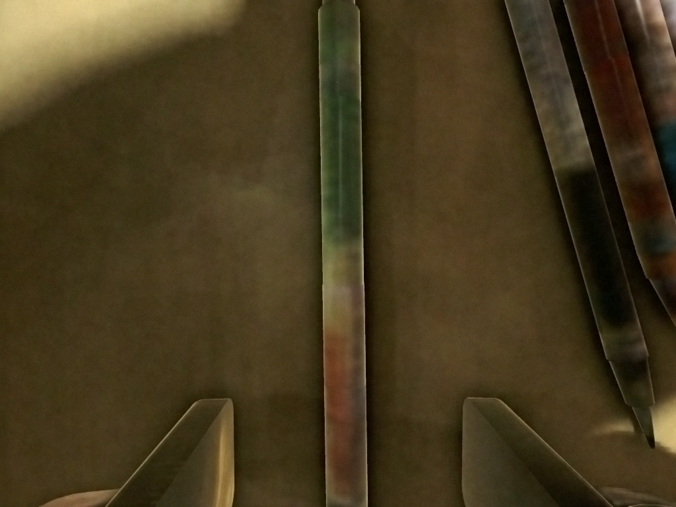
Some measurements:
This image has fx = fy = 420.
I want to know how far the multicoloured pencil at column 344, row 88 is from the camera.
about 80 millimetres
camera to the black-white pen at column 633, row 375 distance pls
about 84 millimetres
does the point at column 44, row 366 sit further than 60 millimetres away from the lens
yes
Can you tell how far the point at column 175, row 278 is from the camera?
about 89 millimetres
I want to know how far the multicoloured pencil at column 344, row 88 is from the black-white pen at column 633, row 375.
about 81 millimetres
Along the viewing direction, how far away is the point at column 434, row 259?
about 89 millimetres
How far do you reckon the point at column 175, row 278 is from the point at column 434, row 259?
about 55 millimetres
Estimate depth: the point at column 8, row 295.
about 88 millimetres
